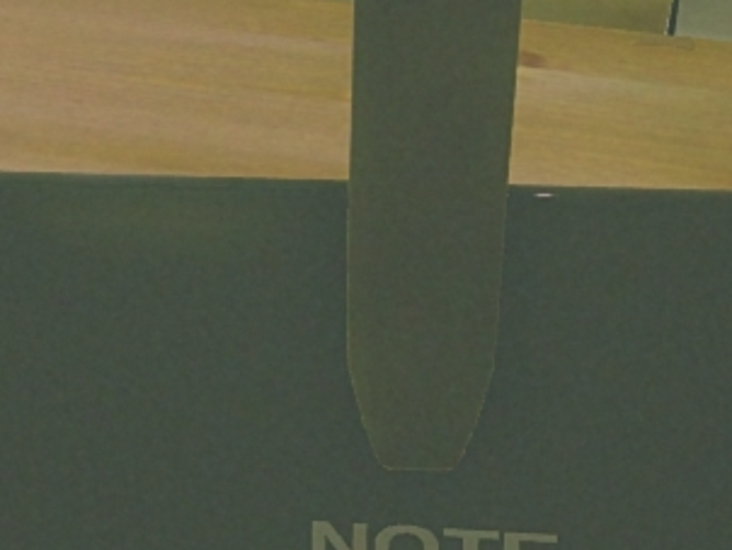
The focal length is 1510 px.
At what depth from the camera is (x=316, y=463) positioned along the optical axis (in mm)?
265

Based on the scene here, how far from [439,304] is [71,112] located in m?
0.465

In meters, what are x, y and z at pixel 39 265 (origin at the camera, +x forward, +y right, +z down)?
(0.257, -0.056, -0.002)

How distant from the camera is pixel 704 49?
0.701m

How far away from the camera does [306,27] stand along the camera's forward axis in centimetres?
72.4

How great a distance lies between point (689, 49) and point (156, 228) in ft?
1.617

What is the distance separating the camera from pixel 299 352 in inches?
10.18

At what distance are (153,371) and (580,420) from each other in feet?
0.241

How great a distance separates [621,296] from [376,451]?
0.157ft

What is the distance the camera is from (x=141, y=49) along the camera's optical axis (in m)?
0.712

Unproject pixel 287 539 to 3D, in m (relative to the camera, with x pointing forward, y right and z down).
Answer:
(0.270, -0.014, 0.047)

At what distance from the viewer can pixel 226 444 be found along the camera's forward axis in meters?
0.265

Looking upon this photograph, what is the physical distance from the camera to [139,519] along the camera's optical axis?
27.1 cm

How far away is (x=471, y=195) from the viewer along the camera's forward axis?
0.735 ft

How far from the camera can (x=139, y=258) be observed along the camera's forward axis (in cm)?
25.5

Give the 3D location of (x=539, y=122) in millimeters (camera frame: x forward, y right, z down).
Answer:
(658, 74, -66)

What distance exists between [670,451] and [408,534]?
0.155ft

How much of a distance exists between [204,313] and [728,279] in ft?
0.284
